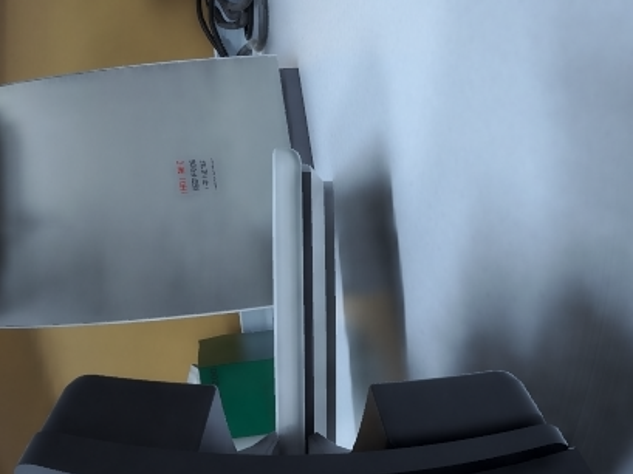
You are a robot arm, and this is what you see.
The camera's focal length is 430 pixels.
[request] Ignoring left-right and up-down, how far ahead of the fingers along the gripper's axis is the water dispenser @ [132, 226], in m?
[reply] 0.136 metres.
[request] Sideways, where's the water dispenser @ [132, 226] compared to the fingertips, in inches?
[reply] Left 4.0 inches.
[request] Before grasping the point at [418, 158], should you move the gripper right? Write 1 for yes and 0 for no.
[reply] 1
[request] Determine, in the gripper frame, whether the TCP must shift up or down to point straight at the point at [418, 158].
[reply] Up.
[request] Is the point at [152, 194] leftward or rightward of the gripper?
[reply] Left.
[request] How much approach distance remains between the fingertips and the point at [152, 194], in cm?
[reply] 14.9 centimetres.
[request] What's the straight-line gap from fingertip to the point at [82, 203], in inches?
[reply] 7.8 inches.
